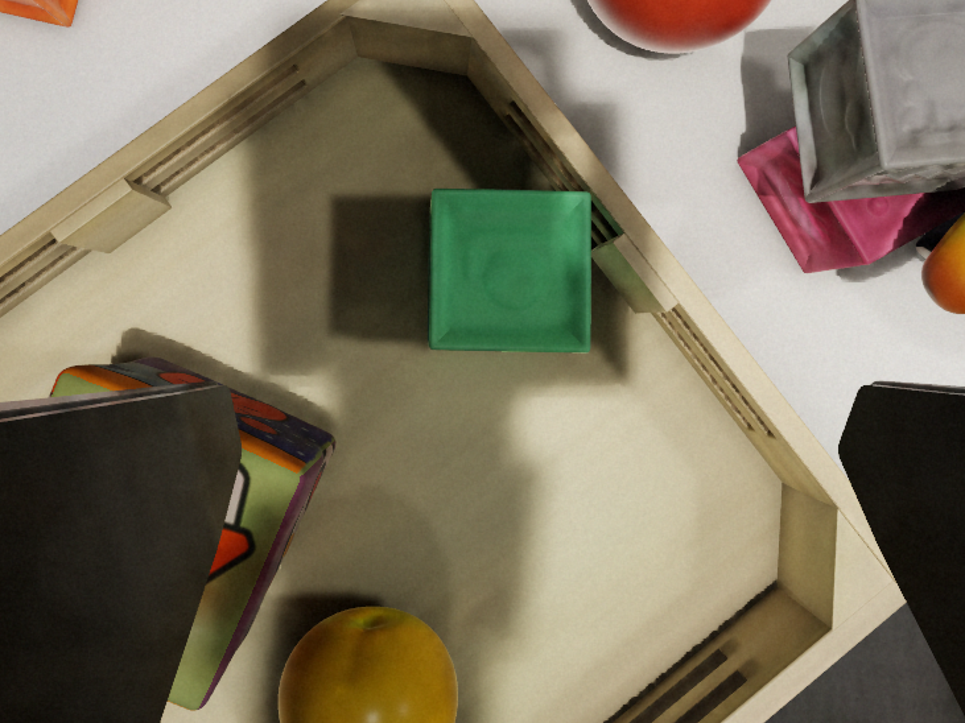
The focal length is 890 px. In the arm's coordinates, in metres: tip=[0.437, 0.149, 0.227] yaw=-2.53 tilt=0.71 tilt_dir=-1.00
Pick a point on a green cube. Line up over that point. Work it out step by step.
Green cube: pixel (510, 272)
Where the gripper would land: (465, 350)
Gap right in the image ~ 0.013 m
Gap up in the image ~ 0.027 m
Image right, in the arm's axes = (cos(yaw), sin(yaw)) = (cos(-2.53), sin(-2.53)) = (-0.819, -0.574)
Image up, in the arm's axes = (-sin(yaw), cos(yaw)) = (0.574, -0.819)
Move = gap right * image right + gap up * image up = 0.013 * (-0.819, -0.574) + 0.027 * (0.574, -0.819) = (0.005, -0.030) m
Goal = tip + move = (0.437, 0.149) + (0.005, -0.030) = (0.442, 0.119) m
Distance to move = sqrt(0.005**2 + (-0.030)**2) = 0.030 m
Lined up already (within 0.02 m)? 0.030 >= 0.02, so no
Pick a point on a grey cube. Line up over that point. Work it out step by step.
Grey cube: pixel (957, 83)
Where the gripper would land: (465, 350)
Gap right in the image ~ 0.140 m
Gap up in the image ~ 0.079 m
Image right, in the arm's axes = (cos(yaw), sin(yaw)) = (cos(-2.53), sin(-2.53)) = (-0.819, -0.574)
Image up, in the arm's axes = (-sin(yaw), cos(yaw)) = (0.574, -0.819)
Move = gap right * image right + gap up * image up = 0.140 * (-0.819, -0.574) + 0.079 * (0.574, -0.819) = (-0.069, -0.145) m
Goal = tip + move = (0.437, 0.149) + (-0.069, -0.145) = (0.368, 0.004) m
Distance to move = sqrt((-0.069)**2 + (-0.145)**2) = 0.161 m
Lined up already (within 0.02 m)? 0.161 >= 0.02, so no
